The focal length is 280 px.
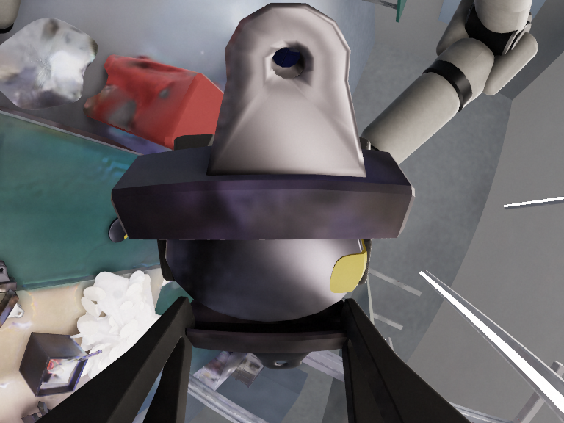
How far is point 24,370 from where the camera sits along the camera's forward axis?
25.9 centimetres

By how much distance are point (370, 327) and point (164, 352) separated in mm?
64

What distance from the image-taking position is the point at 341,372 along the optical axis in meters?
0.600

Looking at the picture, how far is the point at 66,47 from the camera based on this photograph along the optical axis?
1.531ft

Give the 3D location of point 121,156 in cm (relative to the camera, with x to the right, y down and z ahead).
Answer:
(-25.0, -8.6, 38.2)

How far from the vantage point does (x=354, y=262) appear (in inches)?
2.61

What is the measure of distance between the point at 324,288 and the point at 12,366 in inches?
20.82

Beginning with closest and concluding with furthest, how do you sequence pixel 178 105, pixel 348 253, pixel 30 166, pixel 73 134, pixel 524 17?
pixel 348 253
pixel 524 17
pixel 30 166
pixel 73 134
pixel 178 105

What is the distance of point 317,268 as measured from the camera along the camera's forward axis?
67 millimetres

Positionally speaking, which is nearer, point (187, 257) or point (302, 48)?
point (302, 48)

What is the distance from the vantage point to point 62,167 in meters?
0.290

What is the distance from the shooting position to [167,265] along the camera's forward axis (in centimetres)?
7.0

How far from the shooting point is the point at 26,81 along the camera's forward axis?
0.410m

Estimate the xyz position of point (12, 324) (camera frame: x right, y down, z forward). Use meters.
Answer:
(-0.393, 0.165, 0.250)

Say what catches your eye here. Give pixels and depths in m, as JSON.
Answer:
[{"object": "white bag", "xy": [62, 59], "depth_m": 0.469}, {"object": "black open box", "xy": [68, 355], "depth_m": 0.311}]

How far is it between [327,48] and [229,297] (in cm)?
6.6

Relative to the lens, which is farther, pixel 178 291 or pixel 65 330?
pixel 178 291

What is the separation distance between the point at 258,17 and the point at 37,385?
1.703 ft
